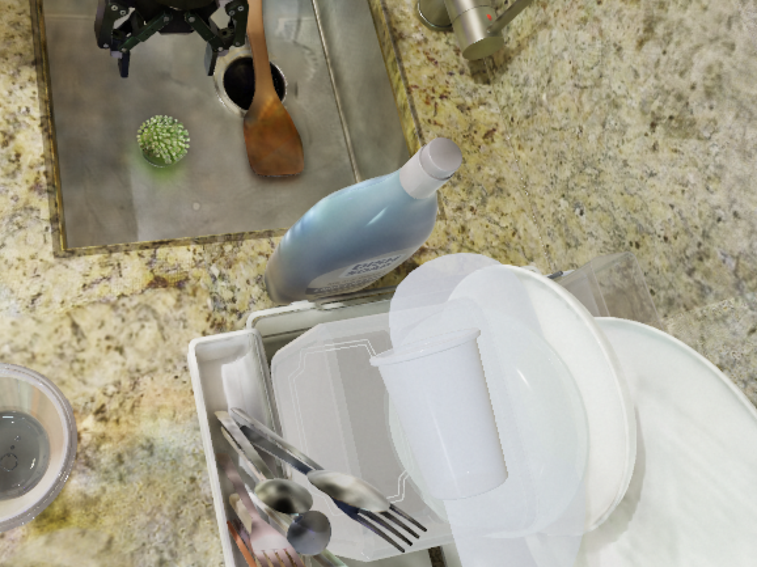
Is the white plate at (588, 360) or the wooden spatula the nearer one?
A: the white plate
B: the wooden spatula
A
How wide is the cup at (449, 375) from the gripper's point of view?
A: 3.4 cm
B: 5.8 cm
B
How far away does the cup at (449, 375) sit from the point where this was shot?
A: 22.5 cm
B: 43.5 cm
B
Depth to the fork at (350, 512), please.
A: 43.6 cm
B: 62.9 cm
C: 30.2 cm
A
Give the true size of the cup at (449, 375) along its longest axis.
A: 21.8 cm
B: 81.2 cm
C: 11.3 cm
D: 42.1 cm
C
